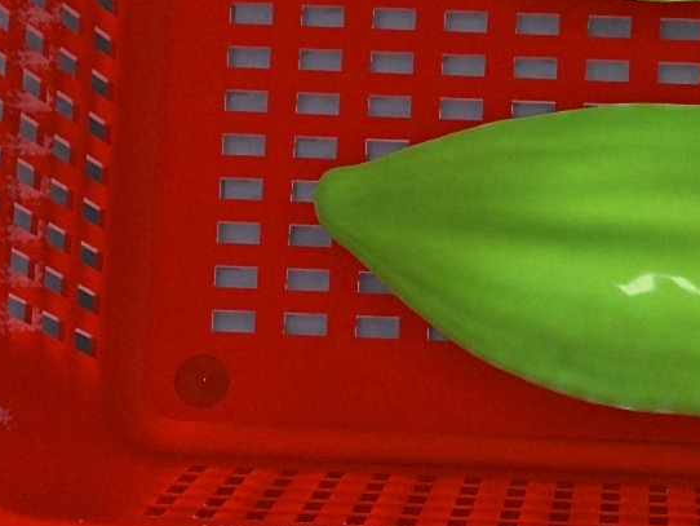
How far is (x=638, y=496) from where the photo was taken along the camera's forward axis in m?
0.779

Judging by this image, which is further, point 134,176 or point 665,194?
point 134,176

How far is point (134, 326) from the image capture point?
0.817 meters

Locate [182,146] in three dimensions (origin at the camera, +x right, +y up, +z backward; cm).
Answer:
(-2.8, 1.9, -82.2)

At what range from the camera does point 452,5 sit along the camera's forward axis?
823 mm

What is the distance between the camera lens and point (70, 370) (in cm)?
79.4

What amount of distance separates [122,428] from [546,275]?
83mm

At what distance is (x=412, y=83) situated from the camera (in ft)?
2.695

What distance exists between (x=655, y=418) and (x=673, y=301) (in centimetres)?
4.8

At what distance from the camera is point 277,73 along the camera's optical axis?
2.700ft

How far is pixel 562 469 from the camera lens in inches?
31.80

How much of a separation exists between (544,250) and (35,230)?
0.262 feet

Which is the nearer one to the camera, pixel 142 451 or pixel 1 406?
pixel 1 406

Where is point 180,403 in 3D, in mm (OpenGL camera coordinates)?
(-28, -23, -816)

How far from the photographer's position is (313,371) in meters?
0.815

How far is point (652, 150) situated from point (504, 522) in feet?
0.244
